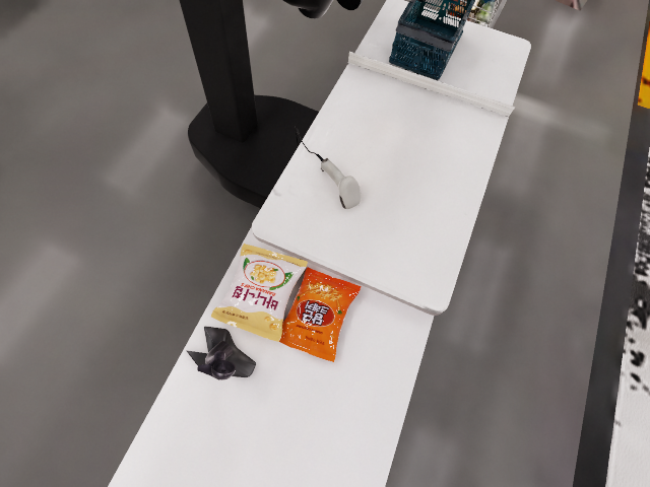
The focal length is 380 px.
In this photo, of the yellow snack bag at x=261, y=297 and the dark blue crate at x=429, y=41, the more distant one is the dark blue crate.
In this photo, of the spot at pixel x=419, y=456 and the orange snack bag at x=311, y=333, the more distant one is the spot at pixel x=419, y=456.
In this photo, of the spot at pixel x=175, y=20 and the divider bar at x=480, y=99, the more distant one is the spot at pixel x=175, y=20.
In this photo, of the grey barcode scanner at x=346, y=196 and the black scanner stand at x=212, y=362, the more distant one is the grey barcode scanner.
